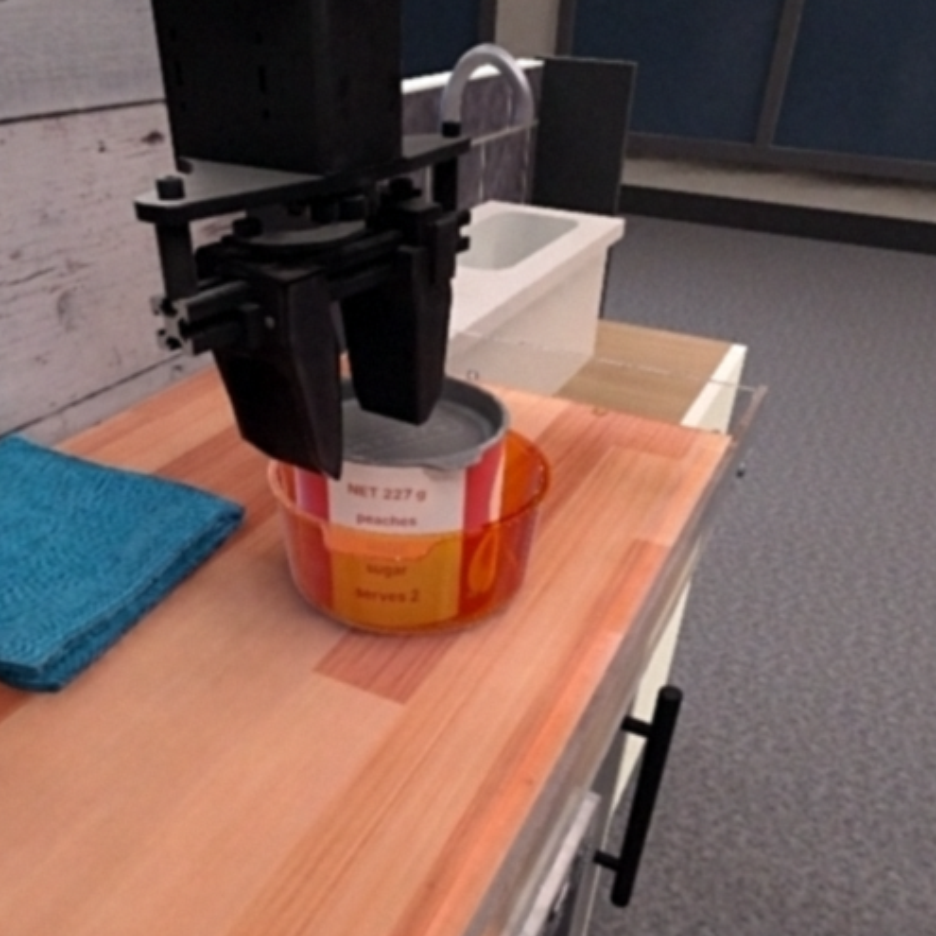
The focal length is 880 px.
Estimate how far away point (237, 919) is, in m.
0.190
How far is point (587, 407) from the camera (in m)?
0.413
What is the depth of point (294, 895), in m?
0.195
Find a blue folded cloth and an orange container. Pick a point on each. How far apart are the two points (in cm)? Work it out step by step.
Blue folded cloth: at (31, 577), depth: about 27.6 cm
Orange container: at (413, 581), depth: about 25.2 cm
Difference across the image: about 12.0 cm
Depth difference = 27.6 - 25.2 = 2.4 cm
Total distance = sqrt(difference across the image^2 + depth difference^2) = sqrt(12.0^2 + 2.4^2) = 12.2 cm
